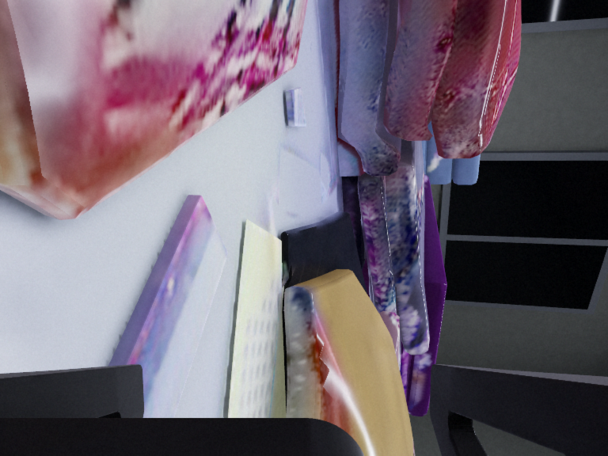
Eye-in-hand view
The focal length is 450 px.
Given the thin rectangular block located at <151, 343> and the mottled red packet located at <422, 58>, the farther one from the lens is the mottled red packet.
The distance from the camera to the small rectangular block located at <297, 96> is 13.7 inches.
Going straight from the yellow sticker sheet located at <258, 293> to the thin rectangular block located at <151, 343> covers 5.1 inches.
